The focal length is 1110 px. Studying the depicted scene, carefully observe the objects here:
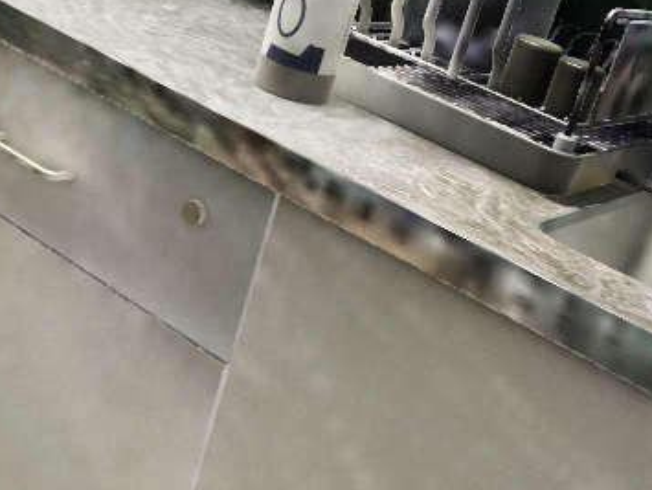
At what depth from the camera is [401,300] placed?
86.6 centimetres

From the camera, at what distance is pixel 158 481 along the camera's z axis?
41.23 inches

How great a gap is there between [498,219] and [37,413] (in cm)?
53.3

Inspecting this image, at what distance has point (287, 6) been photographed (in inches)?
39.32

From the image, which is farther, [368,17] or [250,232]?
[368,17]

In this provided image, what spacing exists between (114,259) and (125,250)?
0.058 ft

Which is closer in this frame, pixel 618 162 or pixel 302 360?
pixel 302 360

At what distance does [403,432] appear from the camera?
882 mm

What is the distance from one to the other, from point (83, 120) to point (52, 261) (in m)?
0.148

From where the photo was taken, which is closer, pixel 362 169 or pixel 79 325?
pixel 362 169

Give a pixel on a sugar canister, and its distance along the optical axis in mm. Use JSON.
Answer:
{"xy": [303, 57], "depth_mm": 1006}

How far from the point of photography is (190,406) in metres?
1.010

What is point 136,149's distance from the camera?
1002 mm

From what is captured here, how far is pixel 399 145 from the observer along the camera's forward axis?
39.05 inches

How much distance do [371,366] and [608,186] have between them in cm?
33.8

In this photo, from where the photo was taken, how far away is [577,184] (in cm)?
99.8

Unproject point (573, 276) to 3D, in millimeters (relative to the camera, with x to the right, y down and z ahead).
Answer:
(179, 22, 804)

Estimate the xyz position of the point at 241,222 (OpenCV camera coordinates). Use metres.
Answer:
(-0.072, -0.019, 0.945)
